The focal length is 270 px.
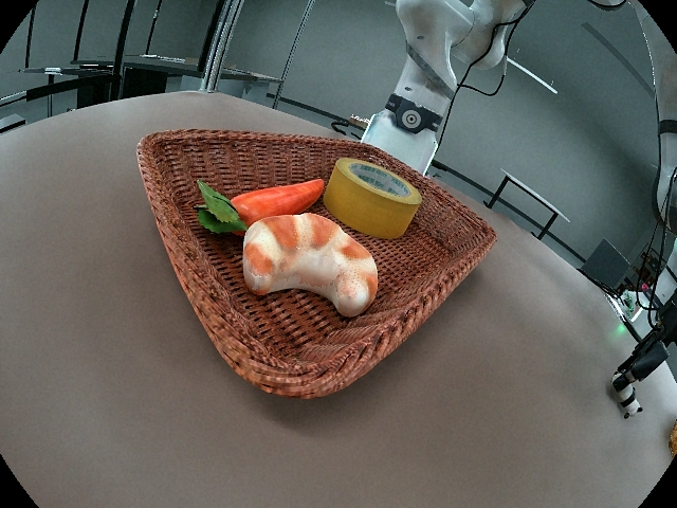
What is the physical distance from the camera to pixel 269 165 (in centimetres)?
27.5

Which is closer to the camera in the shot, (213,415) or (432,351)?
(213,415)

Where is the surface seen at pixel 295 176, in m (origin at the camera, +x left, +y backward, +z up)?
(0.050, -0.304, 0.091)

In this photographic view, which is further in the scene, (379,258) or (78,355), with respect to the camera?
(379,258)

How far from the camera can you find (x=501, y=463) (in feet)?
0.431

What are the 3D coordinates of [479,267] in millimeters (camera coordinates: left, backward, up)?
(-210, -365, -20)

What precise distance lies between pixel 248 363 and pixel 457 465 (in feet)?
0.509

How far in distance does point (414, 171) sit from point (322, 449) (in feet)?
1.159

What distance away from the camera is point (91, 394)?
0.283 ft

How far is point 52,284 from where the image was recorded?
113 millimetres

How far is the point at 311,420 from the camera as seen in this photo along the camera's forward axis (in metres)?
0.131

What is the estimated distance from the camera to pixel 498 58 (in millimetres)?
381

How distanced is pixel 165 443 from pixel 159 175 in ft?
0.511

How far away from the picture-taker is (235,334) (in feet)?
0.290

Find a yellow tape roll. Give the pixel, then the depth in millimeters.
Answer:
(385,202), 268 millimeters

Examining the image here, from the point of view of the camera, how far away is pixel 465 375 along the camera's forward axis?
19.3cm

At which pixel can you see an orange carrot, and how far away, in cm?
(226,210), 17.8 cm

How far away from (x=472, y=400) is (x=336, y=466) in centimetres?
12.2

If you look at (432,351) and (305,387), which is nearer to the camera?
(305,387)
